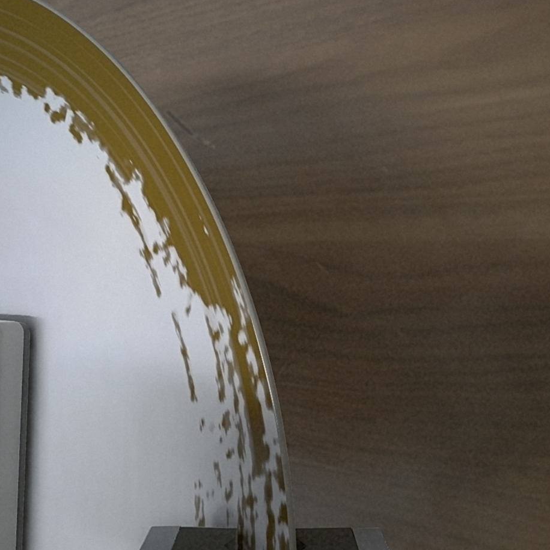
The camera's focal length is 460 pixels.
**Estimate how far from the lens the surface at x=235, y=89 is.**
24 cm

**Please compute the straight-line distance between the surface at x=455, y=169 and the surface at x=296, y=417.**
13 cm

**What's the z-distance of the surface at x=296, y=417 from the camera?**
22 cm

**Note to self: check how much farther the surface at x=455, y=169 is from the camera than the surface at x=155, y=504.**
10 cm

**How far back from the lens is the surface at x=8, y=9?**
11 cm

**Could you estimate how far the surface at x=154, y=528 is from the camera?**
8 cm

